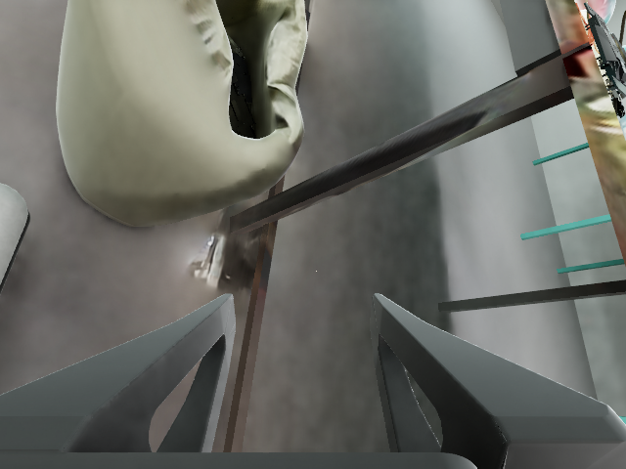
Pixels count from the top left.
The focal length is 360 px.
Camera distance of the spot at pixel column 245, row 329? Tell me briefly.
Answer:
About 70.6 centimeters.
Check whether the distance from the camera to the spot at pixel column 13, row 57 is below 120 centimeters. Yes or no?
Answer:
Yes.
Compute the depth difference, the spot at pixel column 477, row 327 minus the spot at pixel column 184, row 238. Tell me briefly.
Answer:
It's 102.3 centimeters farther away.
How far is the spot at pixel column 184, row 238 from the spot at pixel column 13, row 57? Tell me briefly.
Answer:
Close to 44.9 centimeters.
